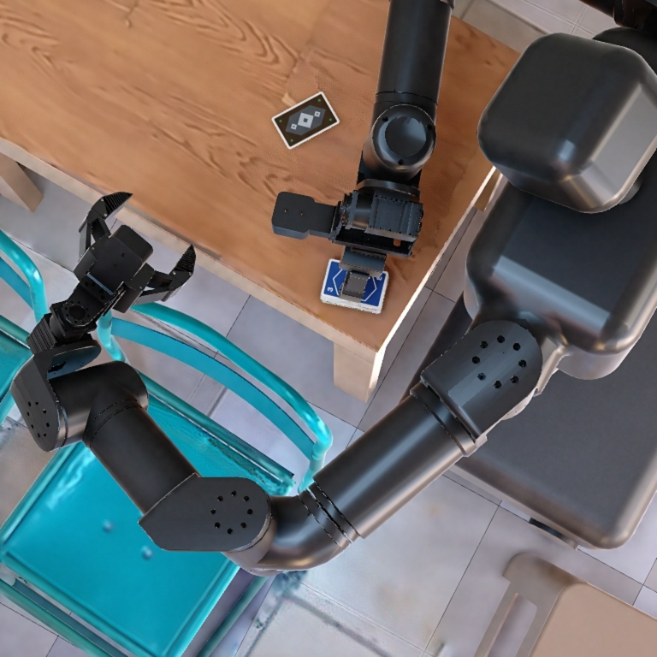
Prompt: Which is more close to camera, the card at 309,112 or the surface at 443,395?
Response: the surface at 443,395

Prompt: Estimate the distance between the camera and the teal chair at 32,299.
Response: ~1.87 meters

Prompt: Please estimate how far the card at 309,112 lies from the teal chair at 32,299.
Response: ~0.47 meters

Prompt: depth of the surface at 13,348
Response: ~2.14 meters

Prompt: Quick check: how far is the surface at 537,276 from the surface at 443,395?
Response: ~0.16 meters

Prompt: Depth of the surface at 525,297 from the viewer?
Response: ~1.37 meters

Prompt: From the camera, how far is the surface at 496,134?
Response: ~1.30 meters

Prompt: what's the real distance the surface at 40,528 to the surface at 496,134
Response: ~1.12 meters

